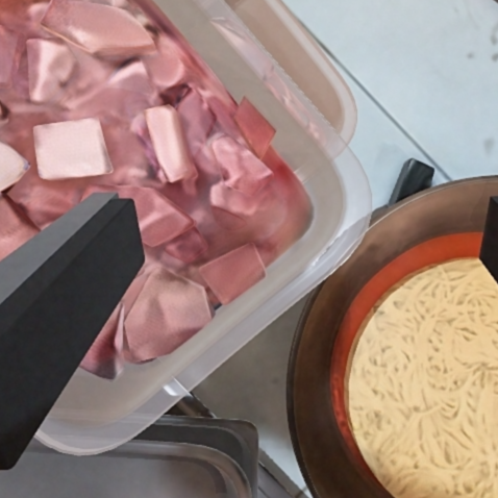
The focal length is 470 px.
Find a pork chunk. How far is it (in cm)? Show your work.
Position in the image: (238, 173)
Opposite edges: (210, 143), (261, 189)
Apparent span = √((261 − 210)² + (189 − 143)²) = 69 px
Real span ≈ 4.8 cm
Distance = focal length × real span ÷ apparent span = 470 × 4.8 ÷ 69 = 32.7 cm
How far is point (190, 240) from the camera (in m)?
0.344
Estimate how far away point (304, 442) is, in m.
0.400
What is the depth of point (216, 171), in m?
0.348
